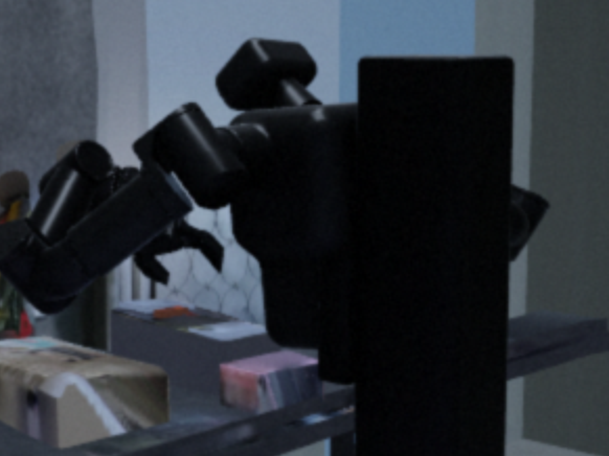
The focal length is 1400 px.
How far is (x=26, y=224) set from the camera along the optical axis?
6.695ft

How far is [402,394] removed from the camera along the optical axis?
2.007m

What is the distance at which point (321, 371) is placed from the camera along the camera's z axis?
81.52 inches

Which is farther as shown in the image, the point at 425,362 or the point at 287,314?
the point at 287,314

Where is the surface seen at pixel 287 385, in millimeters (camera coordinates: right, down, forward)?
(-29, 273, 2425)

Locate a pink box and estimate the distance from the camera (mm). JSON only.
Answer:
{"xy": [237, 396], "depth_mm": 2424}

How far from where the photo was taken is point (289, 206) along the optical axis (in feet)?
6.658

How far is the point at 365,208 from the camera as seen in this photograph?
201.3 centimetres

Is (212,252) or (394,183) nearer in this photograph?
(394,183)

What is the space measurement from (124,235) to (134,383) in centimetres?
40.0

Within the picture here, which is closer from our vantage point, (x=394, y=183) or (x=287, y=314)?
(x=394, y=183)

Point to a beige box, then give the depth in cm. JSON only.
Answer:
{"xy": [15, 379], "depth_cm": 227.4}

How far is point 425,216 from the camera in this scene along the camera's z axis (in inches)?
76.76

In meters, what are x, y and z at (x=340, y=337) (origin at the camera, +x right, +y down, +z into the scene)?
(0.052, 0.160, 2.042)

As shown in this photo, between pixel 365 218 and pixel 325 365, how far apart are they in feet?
0.747

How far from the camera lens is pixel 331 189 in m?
1.998

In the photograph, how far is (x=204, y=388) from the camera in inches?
99.97

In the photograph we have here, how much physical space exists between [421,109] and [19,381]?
2.679 ft

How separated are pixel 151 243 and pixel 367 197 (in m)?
0.495
